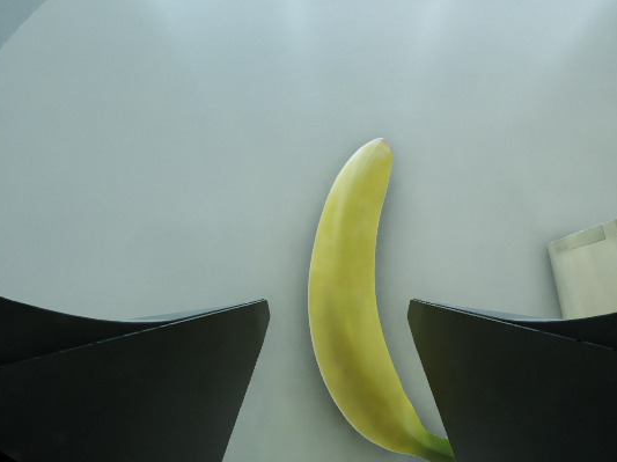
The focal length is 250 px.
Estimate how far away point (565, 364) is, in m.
0.04
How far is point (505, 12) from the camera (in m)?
0.25
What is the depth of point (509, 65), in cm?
22.6
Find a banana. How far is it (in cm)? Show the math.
Position in the image: (349, 283)
Edge pixels: (337, 176), (394, 451)
Size in the image = sqrt((394 - 337)**2 + (451 - 176)**2) = 281 px
Physical size ~ 13.7 cm
Distance = focal length * physical size / size in the image = 250 * 13.7 / 281 = 12.2 cm
